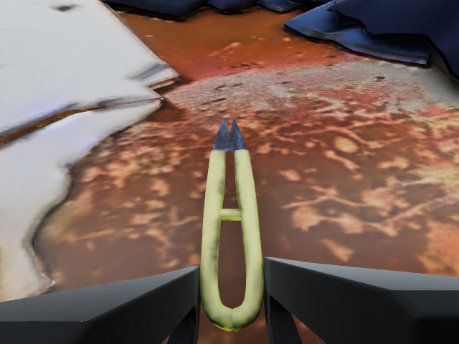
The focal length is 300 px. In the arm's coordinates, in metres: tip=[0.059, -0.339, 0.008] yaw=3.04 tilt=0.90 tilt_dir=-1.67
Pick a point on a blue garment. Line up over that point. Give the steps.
Blue garment: pixel (319, 20)
Where the gripper would land: (232, 306)
Gap right in the picture: about 0.087 m
Gap up in the picture: about 0.264 m
Picture right, in the arm's axes = (cos(yaw), sin(yaw)) = (cos(3.04), sin(3.04)) = (-0.995, 0.101)
Picture up, in the arm's axes = (-sin(yaw), cos(yaw)) = (-0.101, -0.995)
Move = gap right * picture right + gap up * picture up = 0.087 * (-0.995, 0.101) + 0.264 * (-0.101, -0.995) = (-0.113, -0.254) m
Goal = tip + move = (0.059, -0.339) + (-0.113, -0.254) = (-0.054, -0.593) m
Distance to move = sqrt((-0.113)^2 + (-0.254)^2) = 0.278 m
Already lined up (within 0.02 m)? 0.278 >= 0.02, so no
